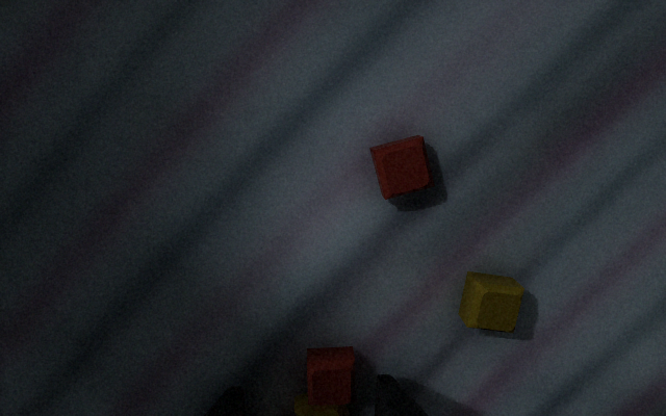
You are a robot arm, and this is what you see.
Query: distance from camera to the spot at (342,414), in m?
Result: approximately 0.108m
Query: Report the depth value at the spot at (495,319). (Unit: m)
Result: approximately 0.103m
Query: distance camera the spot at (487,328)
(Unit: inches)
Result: approximately 4.1in
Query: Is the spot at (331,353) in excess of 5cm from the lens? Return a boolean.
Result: true
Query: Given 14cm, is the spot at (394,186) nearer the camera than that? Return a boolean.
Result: true
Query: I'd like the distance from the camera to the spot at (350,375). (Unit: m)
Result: approximately 0.104m
